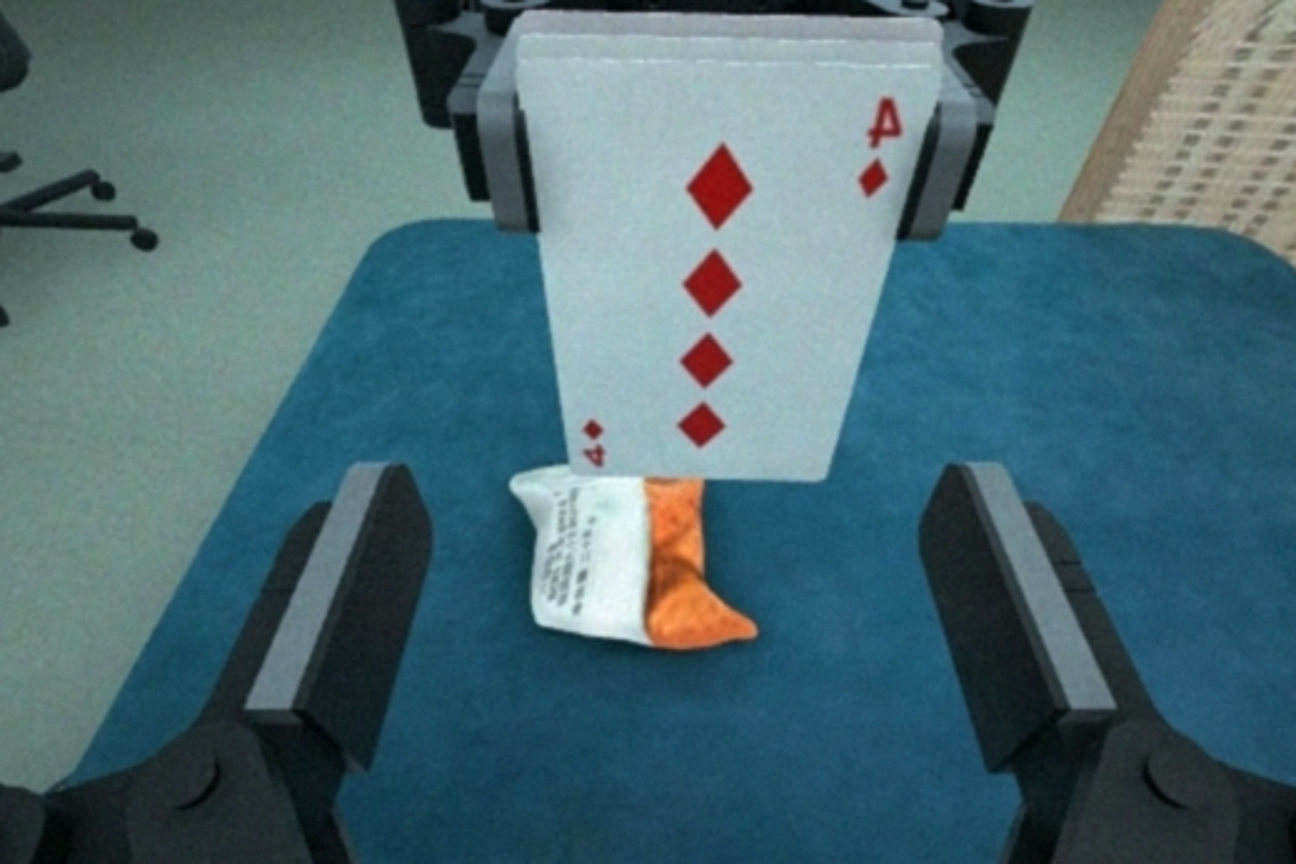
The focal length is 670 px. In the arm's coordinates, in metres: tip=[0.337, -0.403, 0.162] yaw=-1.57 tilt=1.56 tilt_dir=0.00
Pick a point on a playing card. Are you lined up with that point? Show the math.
Playing card: at (705, 275)
Going straight down, the gripper lands at: (665, 808)
Gap right in the picture ≈ 0.005 m
Gap up in the picture ≈ 0.025 m
Picture right, in the arm's axes = (cos(yaw), sin(yaw)) = (cos(-1.57), sin(-1.57)) = (0.001, -1.000)
Picture up, in the arm's axes = (-sin(yaw), cos(yaw)) = (1.000, 0.001)
Move = gap right × picture right + gap up × picture up = 0.005 × (0.001, -1.000) + 0.025 × (1.000, 0.001) = (0.025, -0.005) m
Goal = tip + move = (0.337, -0.403) + (0.025, -0.005) = (0.362, -0.408) m
Length of the move = √(0.025² + (-0.005)²) = 0.025 m
Lined up (within 0.02 m)? 0.025 ≥ 0.02, so no
